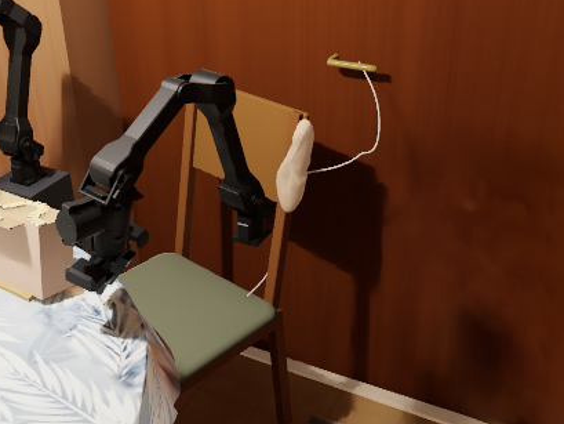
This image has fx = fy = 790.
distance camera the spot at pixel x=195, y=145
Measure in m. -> ~2.08 meters
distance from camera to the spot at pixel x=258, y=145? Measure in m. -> ~1.93 meters
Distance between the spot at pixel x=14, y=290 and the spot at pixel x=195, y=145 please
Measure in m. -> ~0.73 meters
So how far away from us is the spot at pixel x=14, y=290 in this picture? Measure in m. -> ~1.49 meters
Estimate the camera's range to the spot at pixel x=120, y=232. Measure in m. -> ~1.35 meters
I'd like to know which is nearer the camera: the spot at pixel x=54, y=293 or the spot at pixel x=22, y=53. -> the spot at pixel x=54, y=293
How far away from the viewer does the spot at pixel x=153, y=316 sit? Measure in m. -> ~1.93 meters
